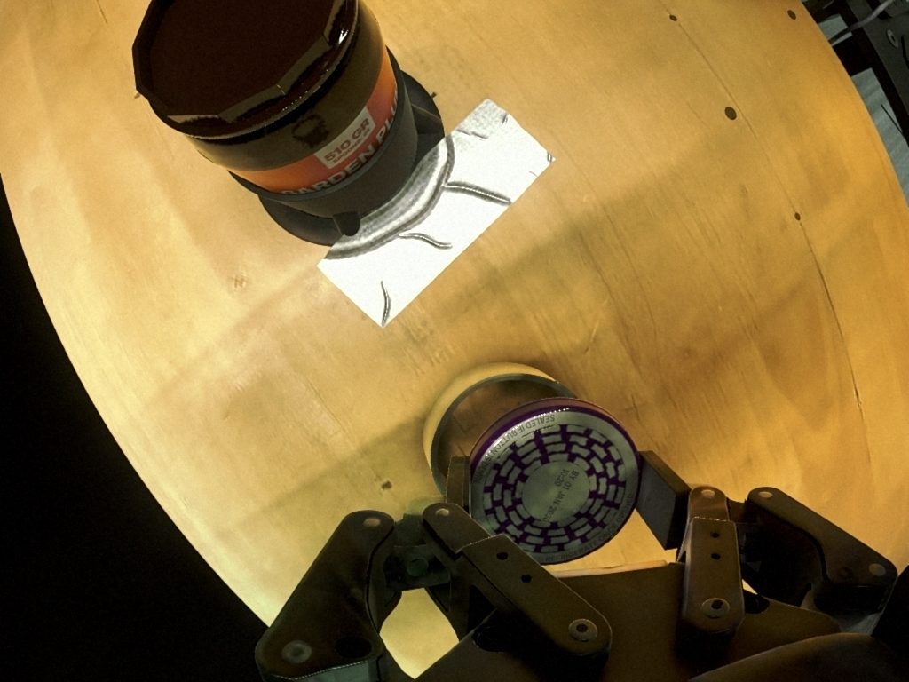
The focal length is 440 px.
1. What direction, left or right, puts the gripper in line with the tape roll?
left
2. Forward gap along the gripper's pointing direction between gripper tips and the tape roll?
approx. 47 millimetres
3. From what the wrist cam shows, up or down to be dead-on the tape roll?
up
